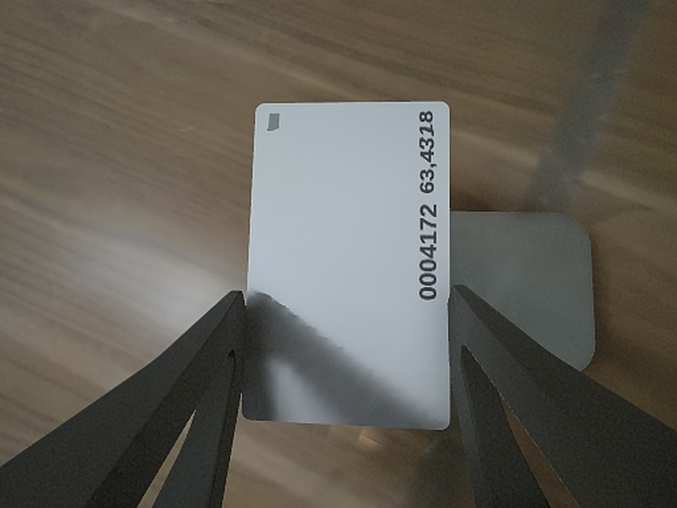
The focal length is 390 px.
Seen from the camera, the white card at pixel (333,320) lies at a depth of 0.105 m.
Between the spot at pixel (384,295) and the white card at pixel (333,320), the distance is 0.015 m.
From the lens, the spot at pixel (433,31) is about 0.192 m away.
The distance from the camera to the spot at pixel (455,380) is 0.096 m.
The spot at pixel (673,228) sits 0.168 m from the camera.
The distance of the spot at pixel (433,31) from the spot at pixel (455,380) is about 0.170 m.
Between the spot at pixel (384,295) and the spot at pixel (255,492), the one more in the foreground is the spot at pixel (384,295).
